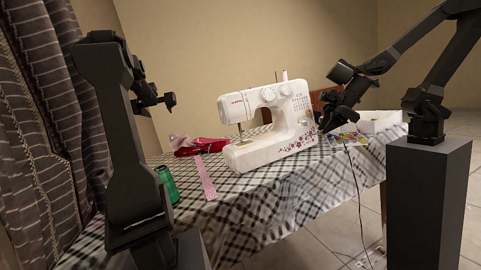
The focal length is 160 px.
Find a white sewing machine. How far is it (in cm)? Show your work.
Location: (291, 92)
Edge pixels: (252, 88), (280, 158)
Span in pixels = sqrt((280 - 252)**2 + (158 - 88)**2) = 75 px
Real span ~ 27.0 cm
Distance = focal length * real span / span in pixels = 160 * 27.0 / 75 = 57.6 cm
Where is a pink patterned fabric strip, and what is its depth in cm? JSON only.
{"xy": [209, 193], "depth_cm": 47.5}
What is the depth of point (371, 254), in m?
0.932
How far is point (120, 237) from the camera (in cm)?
22.9
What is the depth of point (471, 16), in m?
0.414
